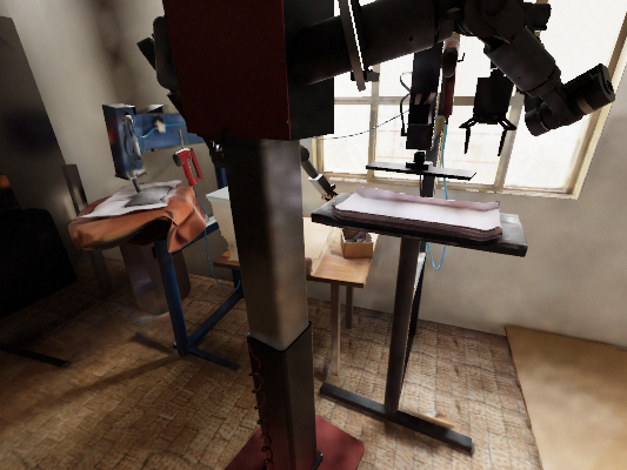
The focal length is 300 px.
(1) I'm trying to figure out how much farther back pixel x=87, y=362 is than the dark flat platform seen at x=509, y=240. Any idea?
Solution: roughly 1.07 m
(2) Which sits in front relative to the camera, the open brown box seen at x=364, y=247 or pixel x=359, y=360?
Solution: the open brown box seen at x=364, y=247
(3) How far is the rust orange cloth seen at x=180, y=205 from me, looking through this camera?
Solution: roughly 1.39 m
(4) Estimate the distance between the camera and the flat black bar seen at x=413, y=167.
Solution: roughly 0.96 m
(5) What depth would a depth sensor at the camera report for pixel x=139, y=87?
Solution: roughly 2.19 m
